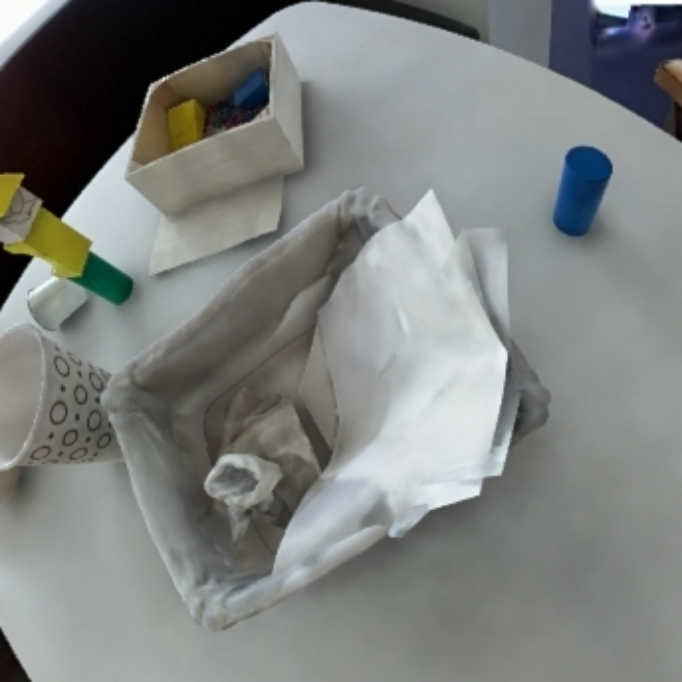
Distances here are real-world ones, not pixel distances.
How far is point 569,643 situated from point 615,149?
1.133 feet

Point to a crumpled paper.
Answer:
(252, 466)

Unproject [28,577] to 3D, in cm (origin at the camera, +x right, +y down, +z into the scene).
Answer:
(-30.5, 20.7, 30.5)

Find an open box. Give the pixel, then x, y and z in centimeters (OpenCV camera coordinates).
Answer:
(173, 183), at (-13.6, -13.1, 33.0)

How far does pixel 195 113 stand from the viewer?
1.225 ft

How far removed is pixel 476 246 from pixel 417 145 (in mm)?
195

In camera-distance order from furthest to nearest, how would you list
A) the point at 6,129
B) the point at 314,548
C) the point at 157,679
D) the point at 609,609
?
the point at 6,129, the point at 157,679, the point at 609,609, the point at 314,548

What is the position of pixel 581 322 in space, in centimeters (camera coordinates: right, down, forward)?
(14.6, -1.6, 24.4)

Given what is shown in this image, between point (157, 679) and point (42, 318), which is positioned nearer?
point (157, 679)

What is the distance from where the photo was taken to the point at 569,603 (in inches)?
7.62

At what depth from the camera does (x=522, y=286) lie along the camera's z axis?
262 millimetres

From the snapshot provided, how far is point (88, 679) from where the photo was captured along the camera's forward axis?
258 mm

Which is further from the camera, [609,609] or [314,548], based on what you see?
[609,609]

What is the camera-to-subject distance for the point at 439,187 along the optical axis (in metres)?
0.302

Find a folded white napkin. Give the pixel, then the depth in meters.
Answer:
(439, 334), 0.173 meters

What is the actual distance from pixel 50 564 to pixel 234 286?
1.032 ft

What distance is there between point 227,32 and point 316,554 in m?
1.111

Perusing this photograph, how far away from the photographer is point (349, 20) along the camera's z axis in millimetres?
410

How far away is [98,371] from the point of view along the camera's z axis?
261mm

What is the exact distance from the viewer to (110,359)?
0.341 metres

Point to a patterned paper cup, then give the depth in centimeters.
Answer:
(44, 419), 20.1 centimeters
